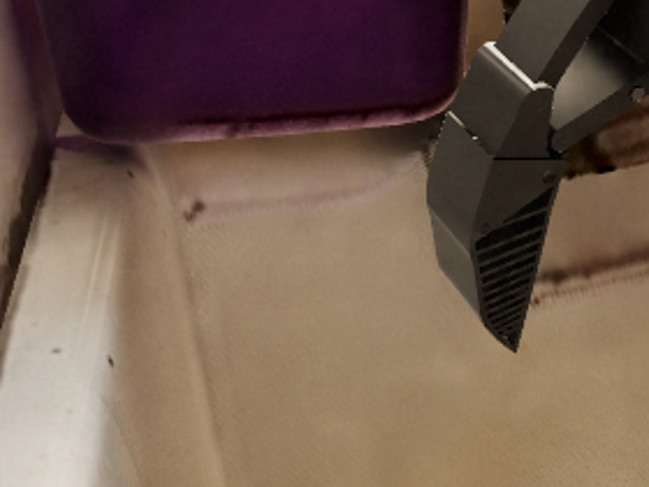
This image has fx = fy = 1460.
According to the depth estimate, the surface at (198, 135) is 21.8 inches from the camera.
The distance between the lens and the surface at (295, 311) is 25.0 inches.
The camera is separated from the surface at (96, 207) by 20.9 inches.
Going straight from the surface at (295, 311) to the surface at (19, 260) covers 6.1 inches.
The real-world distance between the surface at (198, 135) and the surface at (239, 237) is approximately 2.9 inches.
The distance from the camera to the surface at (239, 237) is 24.3 inches.
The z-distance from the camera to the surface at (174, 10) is 20.5 inches.
